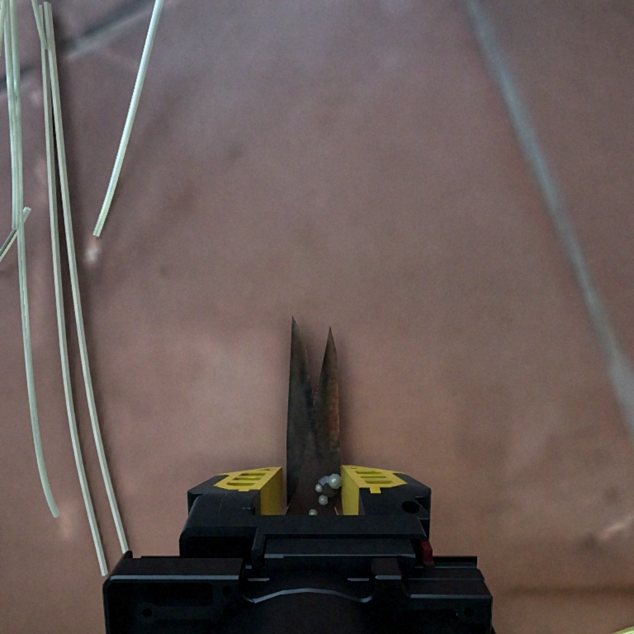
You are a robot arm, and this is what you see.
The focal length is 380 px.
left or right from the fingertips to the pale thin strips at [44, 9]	left
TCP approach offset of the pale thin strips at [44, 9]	6 millimetres
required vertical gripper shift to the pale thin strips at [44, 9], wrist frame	up by 224 millimetres
